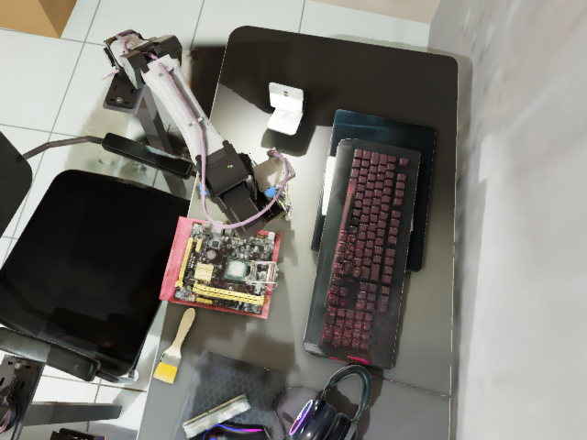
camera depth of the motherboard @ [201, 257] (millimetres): 1094
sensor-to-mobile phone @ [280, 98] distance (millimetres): 1108
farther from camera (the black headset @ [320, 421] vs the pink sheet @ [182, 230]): pink sheet
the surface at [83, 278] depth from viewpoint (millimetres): 1404
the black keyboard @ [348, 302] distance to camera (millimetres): 1047
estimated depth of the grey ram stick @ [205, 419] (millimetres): 979
